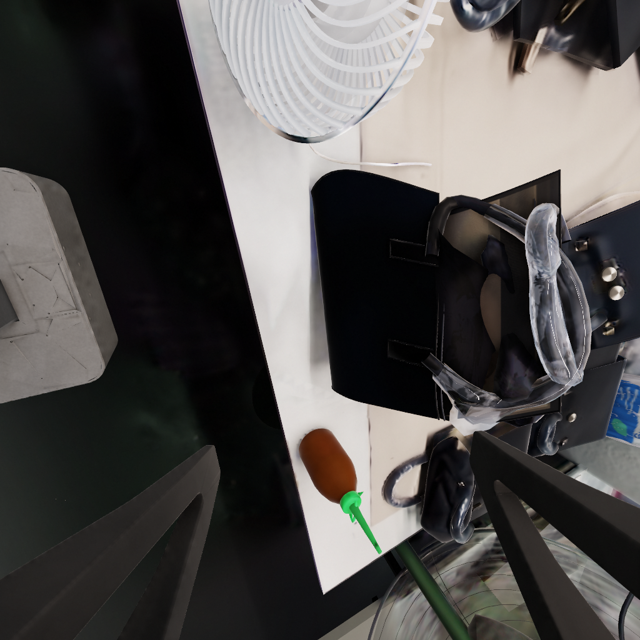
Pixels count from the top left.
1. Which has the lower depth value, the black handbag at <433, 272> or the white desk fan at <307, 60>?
The nearer one is the white desk fan.
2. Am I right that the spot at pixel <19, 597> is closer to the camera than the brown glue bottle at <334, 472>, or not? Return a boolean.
True
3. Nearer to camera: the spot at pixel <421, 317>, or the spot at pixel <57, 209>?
The spot at pixel <421, 317> is closer to the camera.
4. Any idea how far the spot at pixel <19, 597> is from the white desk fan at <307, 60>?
0.24 m or so.
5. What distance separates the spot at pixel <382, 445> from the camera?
The depth is 0.54 m.
